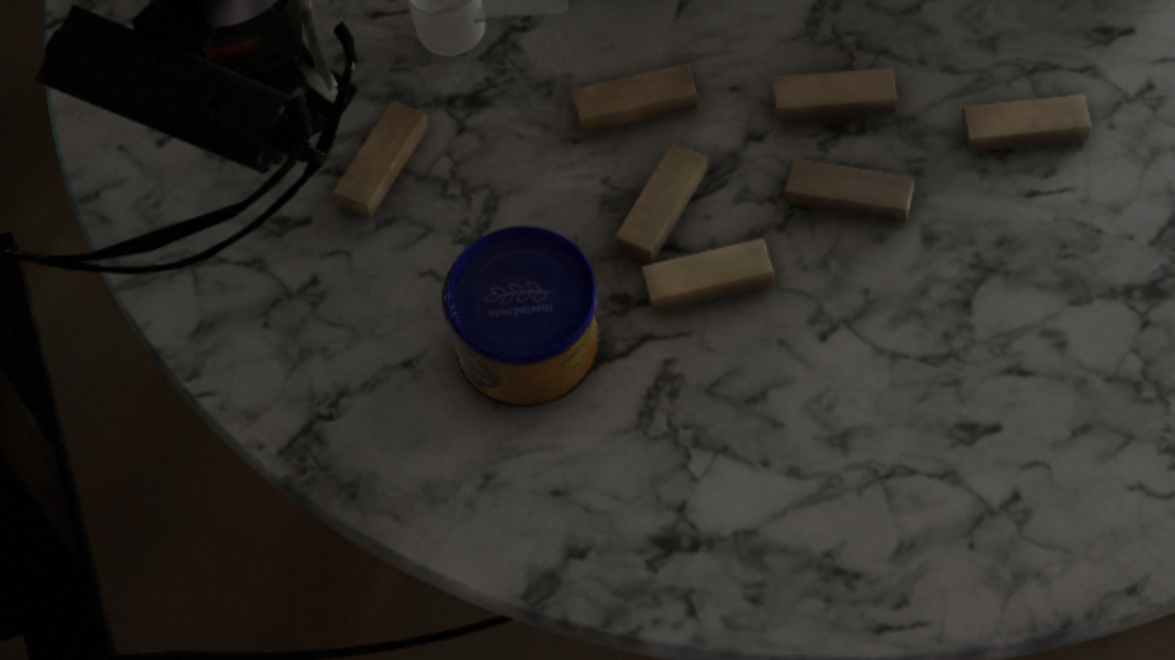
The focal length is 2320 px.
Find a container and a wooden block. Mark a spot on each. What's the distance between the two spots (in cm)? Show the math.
Container: at (528, 286), depth ~ 132.5 cm
Wooden block: at (375, 159), depth ~ 143.7 cm
Offset in the image plane ~ 13.0 cm
Depth offset = 143.7 - 132.5 = 11.2 cm
Total distance = sqrt(offset in the image plane**2 + depth offset**2) = sqrt(13.0**2 + 11.2**2) = 17.2 cm
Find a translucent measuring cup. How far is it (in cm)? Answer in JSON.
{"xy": [441, 17], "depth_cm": 145.4}
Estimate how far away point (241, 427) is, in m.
1.363
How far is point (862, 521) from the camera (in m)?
1.314
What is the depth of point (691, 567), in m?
1.304
